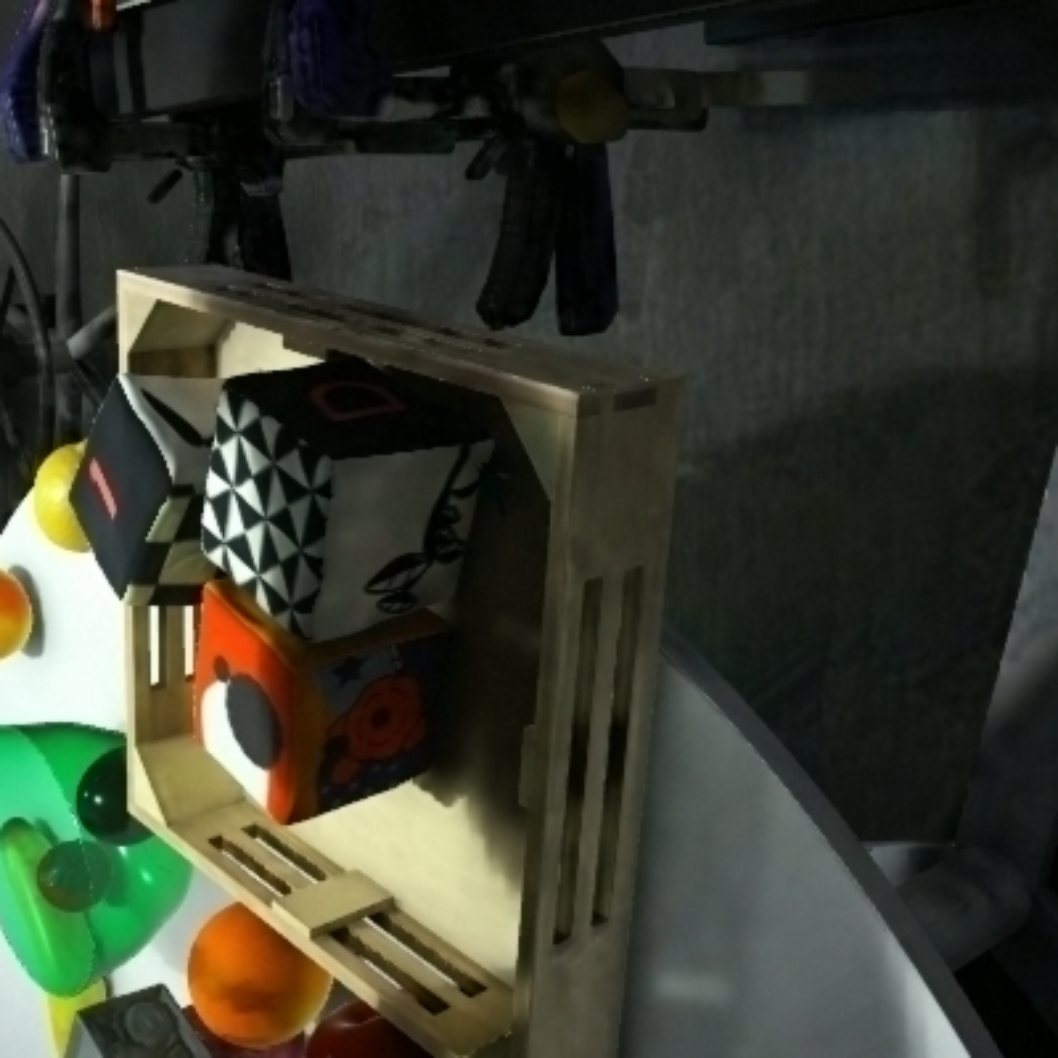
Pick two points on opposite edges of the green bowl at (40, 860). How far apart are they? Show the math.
Real size ≈ 14.7 cm
Edge pixels: (9, 724), (129, 959)
Apparent size = √((129 − 9)² + (959 − 724)²) = 264 px
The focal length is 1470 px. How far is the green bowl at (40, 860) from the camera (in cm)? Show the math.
Depth = focal length × real size ÷ apparent size = 1470 × 14.7 ÷ 264 = 81.9 cm
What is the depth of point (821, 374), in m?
1.340
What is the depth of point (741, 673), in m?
1.470
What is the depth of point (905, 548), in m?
1.302
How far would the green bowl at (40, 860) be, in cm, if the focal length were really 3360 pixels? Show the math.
Depth = focal length × real size ÷ apparent size = 3360 × 14.7 ÷ 264 = 187.1 cm
